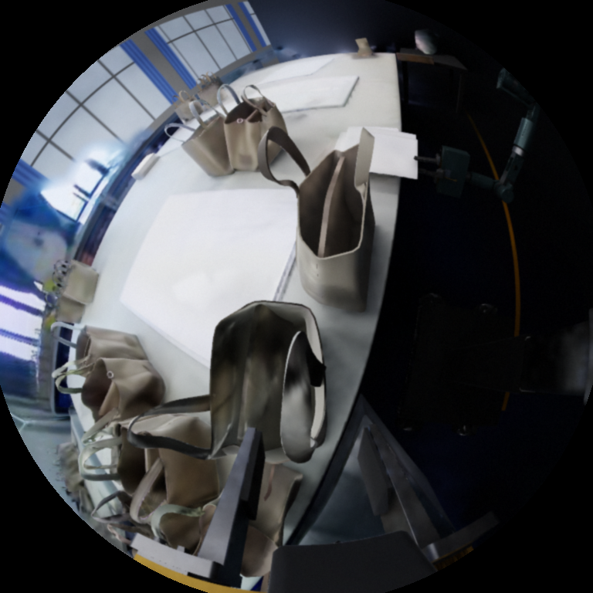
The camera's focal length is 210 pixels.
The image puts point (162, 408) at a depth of 19.4 cm.
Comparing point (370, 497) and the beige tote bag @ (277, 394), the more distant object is the beige tote bag @ (277, 394).
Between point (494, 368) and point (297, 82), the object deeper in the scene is point (297, 82).
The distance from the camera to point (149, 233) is 89.3 cm.
